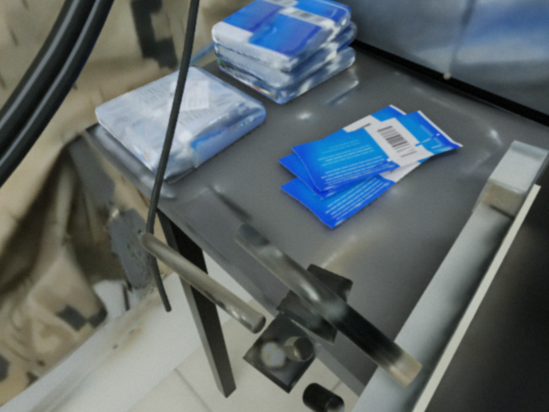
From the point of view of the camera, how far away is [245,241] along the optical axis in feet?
0.61

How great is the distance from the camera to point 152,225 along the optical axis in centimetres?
30.6

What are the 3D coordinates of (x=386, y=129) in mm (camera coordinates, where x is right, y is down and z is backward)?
(95, -66, -369)

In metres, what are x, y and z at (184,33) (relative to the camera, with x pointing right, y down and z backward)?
(-0.100, -0.192, -0.466)

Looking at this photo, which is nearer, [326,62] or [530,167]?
[530,167]

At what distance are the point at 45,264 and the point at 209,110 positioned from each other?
283 millimetres

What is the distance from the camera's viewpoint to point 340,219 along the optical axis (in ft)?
1.02

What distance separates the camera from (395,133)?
36.5 cm

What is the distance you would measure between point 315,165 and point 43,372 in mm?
445

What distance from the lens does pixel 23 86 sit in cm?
17.1

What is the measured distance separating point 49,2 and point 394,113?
314mm

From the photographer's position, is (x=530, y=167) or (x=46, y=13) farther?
(x=46, y=13)

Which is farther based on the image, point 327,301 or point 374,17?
point 374,17

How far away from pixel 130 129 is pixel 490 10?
12.42 inches

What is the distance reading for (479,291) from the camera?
0.17 m

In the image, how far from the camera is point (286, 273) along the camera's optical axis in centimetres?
17.4

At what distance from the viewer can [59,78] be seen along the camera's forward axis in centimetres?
17.9
